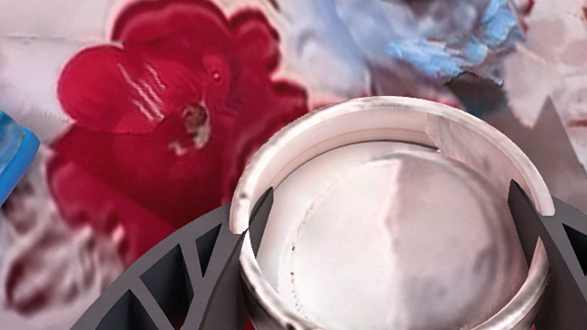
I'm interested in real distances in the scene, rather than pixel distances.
The point at (405,203) and the point at (284,305) sit about 4.0 centimetres from each other.
The camera sees the point at (405,203) at a depth of 16.9 centimetres.
The point at (26,132) appears at a camera distance of 20.9 centimetres.
